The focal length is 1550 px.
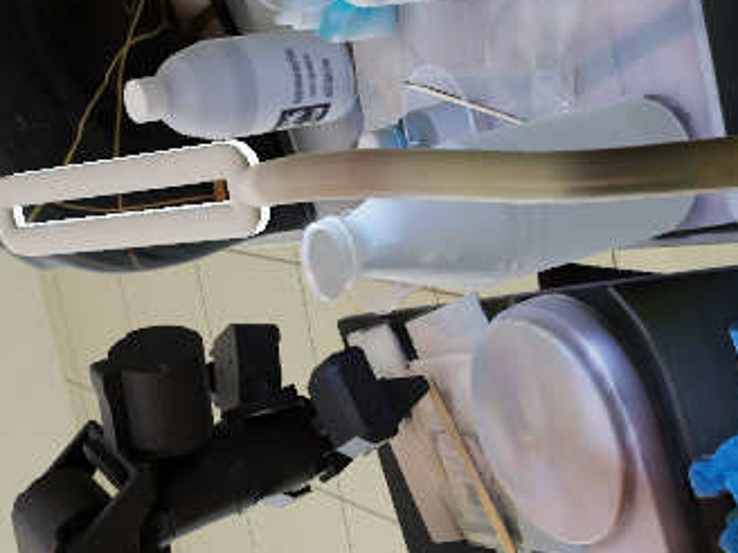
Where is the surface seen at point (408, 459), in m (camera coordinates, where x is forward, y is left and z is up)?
(1.173, -0.030, -0.139)

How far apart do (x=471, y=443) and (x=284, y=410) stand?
13.9 centimetres

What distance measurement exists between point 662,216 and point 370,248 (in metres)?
0.177

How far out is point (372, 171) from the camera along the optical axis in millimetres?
544

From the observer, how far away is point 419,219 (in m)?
0.774

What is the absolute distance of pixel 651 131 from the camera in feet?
2.736

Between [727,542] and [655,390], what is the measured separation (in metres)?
0.098

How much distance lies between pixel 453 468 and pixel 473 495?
25 millimetres

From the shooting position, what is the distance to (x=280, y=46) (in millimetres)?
1136

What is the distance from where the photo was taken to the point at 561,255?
0.816m

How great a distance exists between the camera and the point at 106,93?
1.276 metres

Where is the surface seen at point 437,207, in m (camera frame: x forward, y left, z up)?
(0.776, -0.034, 0.034)

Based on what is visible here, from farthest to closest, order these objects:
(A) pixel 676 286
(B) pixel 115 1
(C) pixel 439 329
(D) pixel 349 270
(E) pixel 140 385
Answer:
(B) pixel 115 1, (C) pixel 439 329, (E) pixel 140 385, (A) pixel 676 286, (D) pixel 349 270

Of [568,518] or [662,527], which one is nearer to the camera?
[662,527]

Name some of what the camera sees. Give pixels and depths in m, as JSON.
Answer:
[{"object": "kitchen scale", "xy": [581, 446], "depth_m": 0.913}]

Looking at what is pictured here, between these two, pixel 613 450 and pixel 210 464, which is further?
pixel 210 464

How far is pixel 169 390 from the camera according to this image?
36.05 inches

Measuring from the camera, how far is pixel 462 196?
1.722 ft
